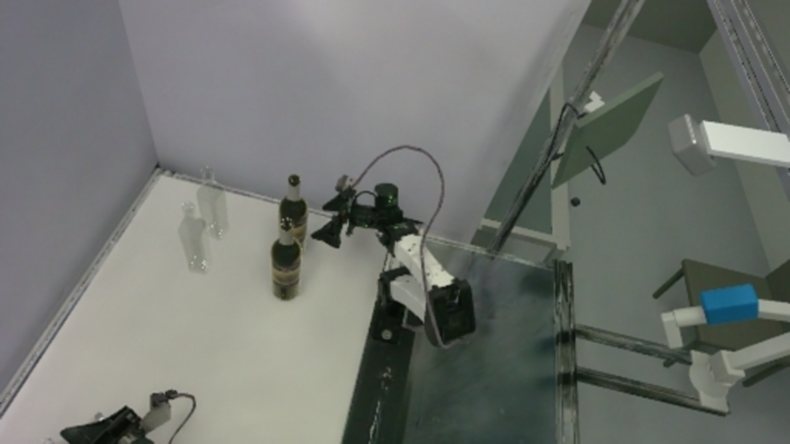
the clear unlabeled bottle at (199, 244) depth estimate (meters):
1.27
